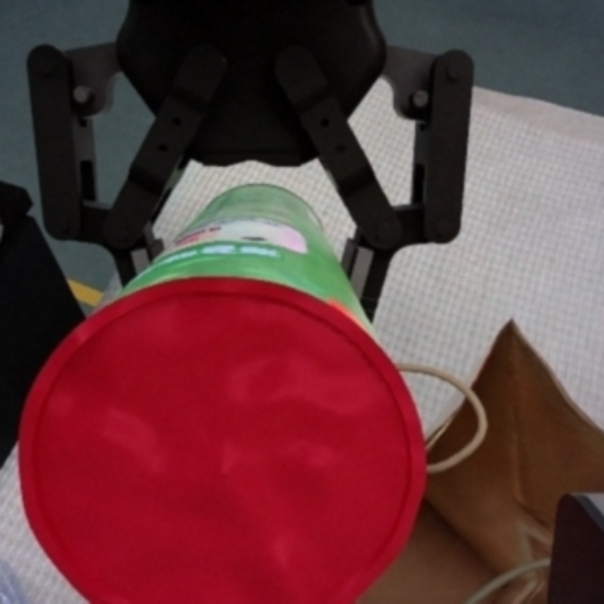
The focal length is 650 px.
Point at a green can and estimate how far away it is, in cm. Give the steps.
Position in the image: (217, 488)
Edges: (77, 592), (369, 320)
Apparent size = sqrt((369 - 77)^2 + (592 - 320)^2) = 399 px
Real size ≈ 6.6 cm
Depth = focal length * real size / apparent size = 650 * 6.6 / 399 = 10.8 cm
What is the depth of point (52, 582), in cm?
51.0
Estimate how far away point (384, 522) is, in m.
0.107
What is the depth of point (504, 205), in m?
0.708
